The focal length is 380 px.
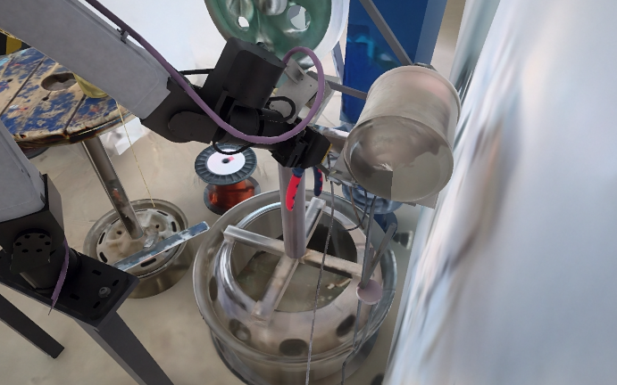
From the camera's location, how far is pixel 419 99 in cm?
49.5

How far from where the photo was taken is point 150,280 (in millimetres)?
1373

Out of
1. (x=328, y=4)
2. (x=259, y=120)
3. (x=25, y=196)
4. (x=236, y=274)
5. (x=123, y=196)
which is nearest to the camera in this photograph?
(x=25, y=196)

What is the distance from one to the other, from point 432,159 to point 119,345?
620 mm

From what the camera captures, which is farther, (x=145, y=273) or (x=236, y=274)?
(x=236, y=274)

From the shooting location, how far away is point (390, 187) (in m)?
0.522

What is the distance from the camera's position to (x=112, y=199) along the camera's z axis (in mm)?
1267

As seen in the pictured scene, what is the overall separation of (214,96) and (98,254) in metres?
1.214

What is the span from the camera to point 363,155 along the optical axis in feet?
1.647

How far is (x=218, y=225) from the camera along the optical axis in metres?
1.314

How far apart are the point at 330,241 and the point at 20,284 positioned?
112.6cm

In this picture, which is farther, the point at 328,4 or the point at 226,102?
the point at 328,4

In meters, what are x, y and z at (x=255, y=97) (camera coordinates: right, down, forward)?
(-0.063, -0.114, 0.459)

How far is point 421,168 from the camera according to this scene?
0.483 meters

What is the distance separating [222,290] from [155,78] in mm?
841

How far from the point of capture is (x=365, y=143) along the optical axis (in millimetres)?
489

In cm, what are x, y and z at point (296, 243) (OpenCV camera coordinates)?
(-3.3, 14.5, 108.5)
